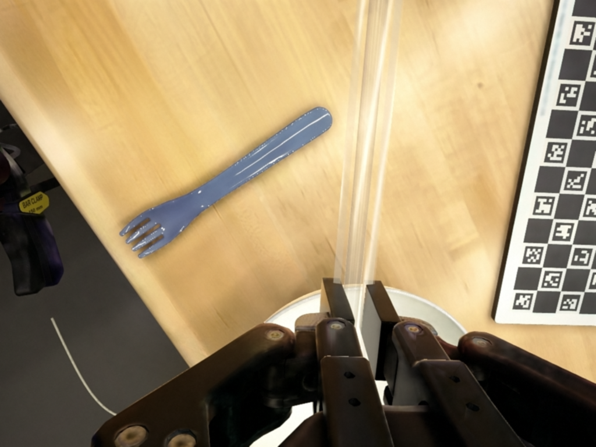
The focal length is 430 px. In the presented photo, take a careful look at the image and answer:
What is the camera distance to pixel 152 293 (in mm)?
336

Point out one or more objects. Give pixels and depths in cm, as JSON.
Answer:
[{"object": "clear plastic tube", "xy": [361, 199], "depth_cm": 15.7}, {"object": "blue plastic utensil", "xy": [186, 206], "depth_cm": 30.9}]

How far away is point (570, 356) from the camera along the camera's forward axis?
0.375 m

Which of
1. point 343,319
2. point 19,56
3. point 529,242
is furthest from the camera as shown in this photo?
point 529,242

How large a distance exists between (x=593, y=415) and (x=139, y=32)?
30.3 cm

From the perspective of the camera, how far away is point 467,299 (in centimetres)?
35.3

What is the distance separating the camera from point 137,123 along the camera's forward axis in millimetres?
298

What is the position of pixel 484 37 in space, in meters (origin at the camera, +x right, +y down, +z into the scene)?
(0.128, -0.127, 0.294)

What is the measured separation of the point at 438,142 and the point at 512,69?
0.070 metres

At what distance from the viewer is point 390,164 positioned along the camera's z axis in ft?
1.038

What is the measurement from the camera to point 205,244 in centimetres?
32.6

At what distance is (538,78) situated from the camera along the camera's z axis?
0.997ft

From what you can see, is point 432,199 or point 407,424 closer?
point 407,424

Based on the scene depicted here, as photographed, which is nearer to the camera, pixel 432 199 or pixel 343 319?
pixel 343 319

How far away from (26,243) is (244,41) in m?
0.305

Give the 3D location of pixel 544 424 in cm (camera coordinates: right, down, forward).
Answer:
(6.2, 5.1, 10.8)

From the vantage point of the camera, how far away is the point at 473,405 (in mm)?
91
